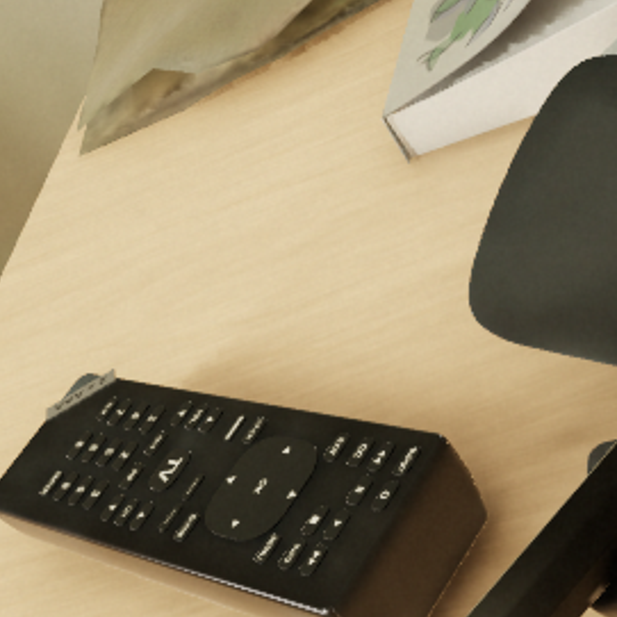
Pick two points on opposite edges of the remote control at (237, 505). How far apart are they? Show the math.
Real span: about 5.5 cm
Edges: (206, 600), (271, 405)
Apparent span = sqrt((271 - 206)^2 + (600 - 405)^2) = 206 px
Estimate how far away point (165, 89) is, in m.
0.67
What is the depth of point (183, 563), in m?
0.39
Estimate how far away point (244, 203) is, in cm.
56.1
